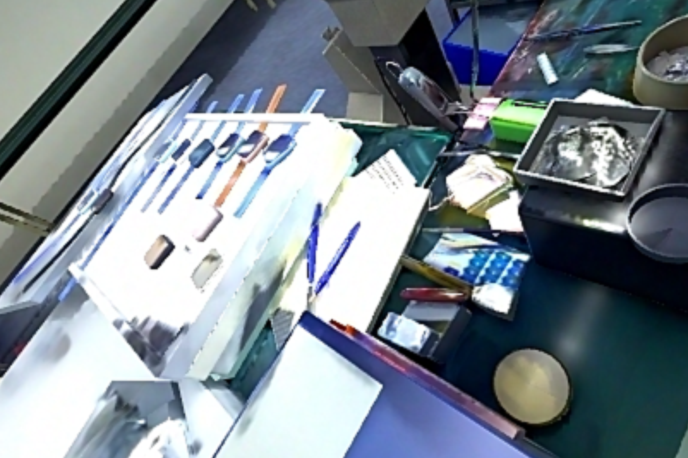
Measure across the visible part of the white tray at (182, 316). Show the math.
Actual size ≈ 35.4 cm
Opposite edges: (120, 332), (254, 113)
Size in pixels = √((254 − 120)² + (332 − 113)²) = 257 px
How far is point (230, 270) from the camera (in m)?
0.384
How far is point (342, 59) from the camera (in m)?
0.995
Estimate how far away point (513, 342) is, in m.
0.308
